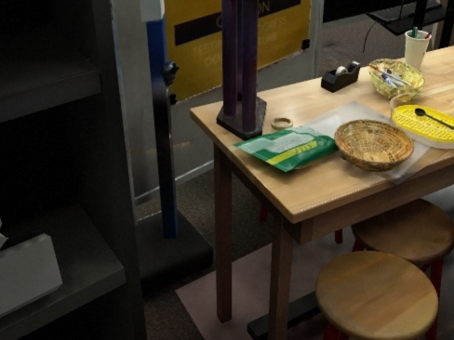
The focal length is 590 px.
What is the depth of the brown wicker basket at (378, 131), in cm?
155.9
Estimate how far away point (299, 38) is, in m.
2.932
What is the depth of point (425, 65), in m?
2.196
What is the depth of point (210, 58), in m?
2.543
